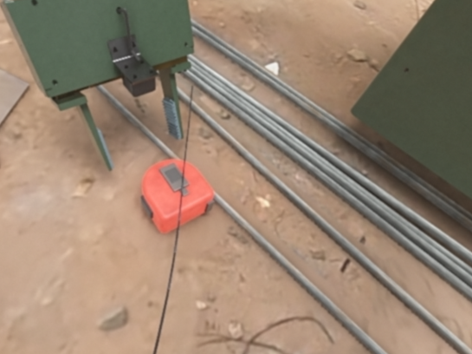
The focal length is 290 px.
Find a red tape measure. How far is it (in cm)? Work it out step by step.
Pixel: (163, 173)
Opposite edges: (157, 228), (163, 160)
Span in the image = sqrt((163 - 157)^2 + (228 - 160)^2) = 68 px
Real span: about 7.3 cm
Depth = focal length * real span / span in the image = 290 * 7.3 / 68 = 31.1 cm
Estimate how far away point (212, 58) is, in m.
0.49
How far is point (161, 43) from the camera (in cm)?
28.1
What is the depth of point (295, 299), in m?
0.29
